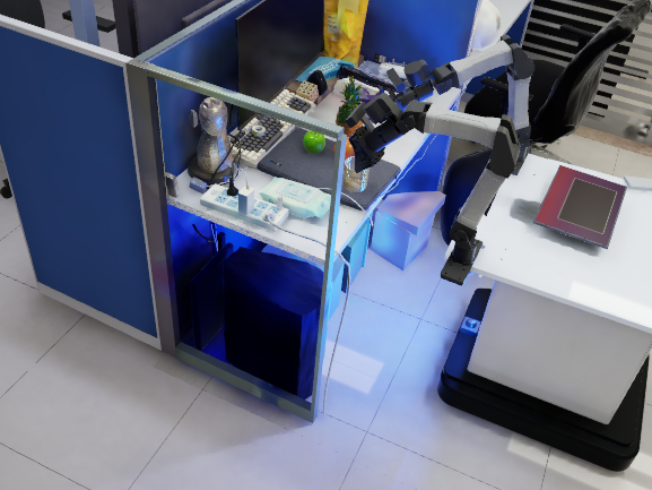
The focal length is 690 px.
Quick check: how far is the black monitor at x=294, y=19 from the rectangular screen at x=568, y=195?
1.05 meters
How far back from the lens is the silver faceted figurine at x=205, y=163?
2.17 meters
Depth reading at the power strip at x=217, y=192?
2.12 meters
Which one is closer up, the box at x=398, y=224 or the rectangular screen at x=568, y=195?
the rectangular screen
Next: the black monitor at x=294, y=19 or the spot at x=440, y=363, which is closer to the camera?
the black monitor at x=294, y=19
